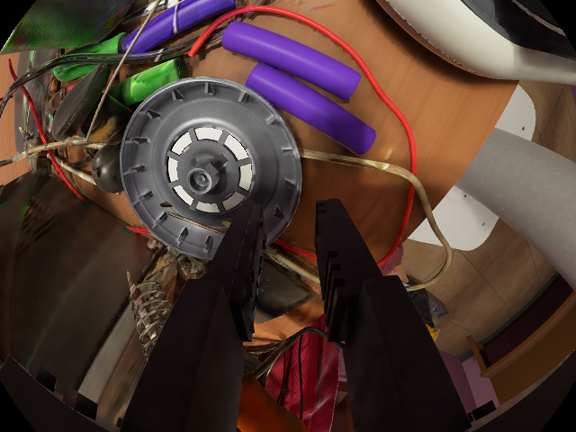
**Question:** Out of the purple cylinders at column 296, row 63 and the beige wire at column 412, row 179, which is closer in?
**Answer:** The purple cylinders

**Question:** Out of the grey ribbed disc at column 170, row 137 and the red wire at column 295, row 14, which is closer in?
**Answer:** The red wire

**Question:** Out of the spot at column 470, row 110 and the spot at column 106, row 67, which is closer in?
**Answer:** The spot at column 106, row 67

